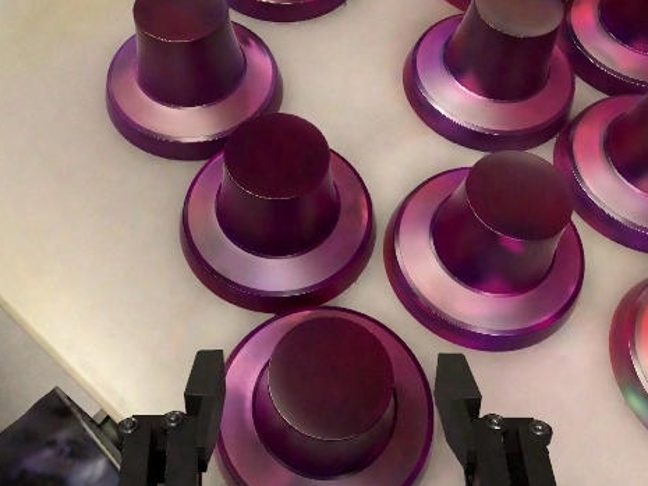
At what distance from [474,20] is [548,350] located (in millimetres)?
132

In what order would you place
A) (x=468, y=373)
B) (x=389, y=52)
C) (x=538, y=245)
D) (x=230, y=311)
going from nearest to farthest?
(x=468, y=373), (x=538, y=245), (x=230, y=311), (x=389, y=52)

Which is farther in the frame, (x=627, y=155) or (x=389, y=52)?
(x=389, y=52)

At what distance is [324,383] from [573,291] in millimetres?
111

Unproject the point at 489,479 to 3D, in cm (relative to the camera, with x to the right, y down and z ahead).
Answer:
(3.6, 5.2, 14.2)

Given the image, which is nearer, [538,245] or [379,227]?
[538,245]

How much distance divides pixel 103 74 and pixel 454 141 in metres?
0.160

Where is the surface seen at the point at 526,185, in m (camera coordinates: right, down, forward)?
(0.068, -0.019, 0.217)

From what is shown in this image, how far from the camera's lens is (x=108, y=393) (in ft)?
0.733

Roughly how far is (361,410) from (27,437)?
0.564 ft

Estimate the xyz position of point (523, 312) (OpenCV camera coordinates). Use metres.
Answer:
(0.072, 0.025, 0.232)

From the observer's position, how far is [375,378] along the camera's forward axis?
183 millimetres

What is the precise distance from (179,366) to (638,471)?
6.41 inches

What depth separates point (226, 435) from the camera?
0.208 meters

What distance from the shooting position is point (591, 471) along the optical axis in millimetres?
220

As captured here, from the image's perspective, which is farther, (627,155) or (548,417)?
(627,155)

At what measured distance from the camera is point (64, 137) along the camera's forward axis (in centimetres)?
27.4

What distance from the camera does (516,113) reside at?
27.4 cm

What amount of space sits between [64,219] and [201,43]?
0.088 meters

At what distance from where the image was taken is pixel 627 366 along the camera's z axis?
23.0 centimetres

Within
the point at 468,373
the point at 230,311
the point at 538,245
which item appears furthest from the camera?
the point at 230,311

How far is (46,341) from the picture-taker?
0.231 meters

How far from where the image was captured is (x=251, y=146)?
0.717 feet
